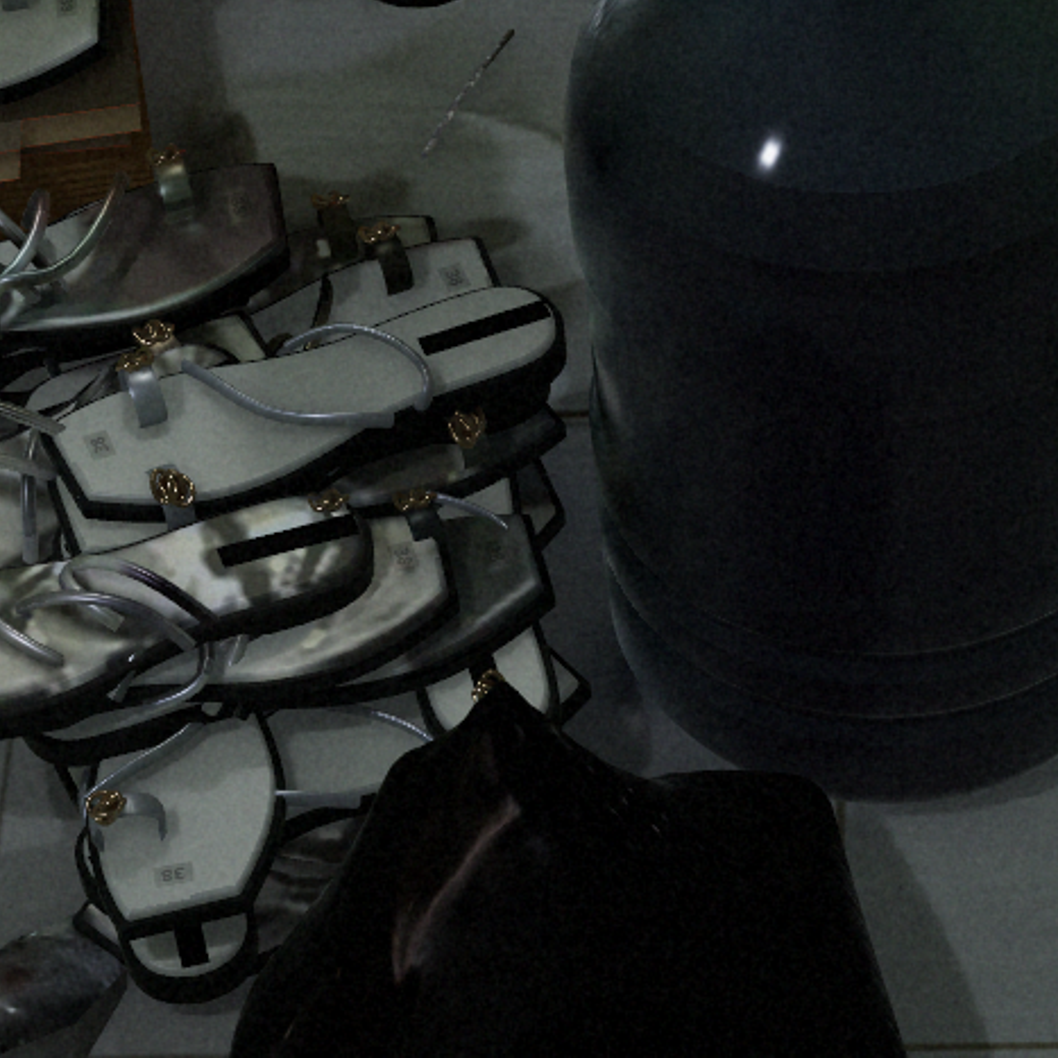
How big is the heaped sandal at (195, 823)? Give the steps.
True size: about 9.2 cm
Edges: (88, 849), (285, 802)
Apparent size = sqrt((285 - 88)^2 + (849 - 802)^2) = 203 px
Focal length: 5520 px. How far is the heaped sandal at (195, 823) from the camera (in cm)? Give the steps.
Depth = focal length * true size / apparent size = 5520 * 9.2 / 203 = 250.2 cm
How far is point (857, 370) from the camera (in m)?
2.331
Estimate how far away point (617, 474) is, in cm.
251.0
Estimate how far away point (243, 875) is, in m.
2.493
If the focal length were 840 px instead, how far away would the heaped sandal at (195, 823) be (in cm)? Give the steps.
Depth = focal length * true size / apparent size = 840 * 9.2 / 203 = 38.1 cm
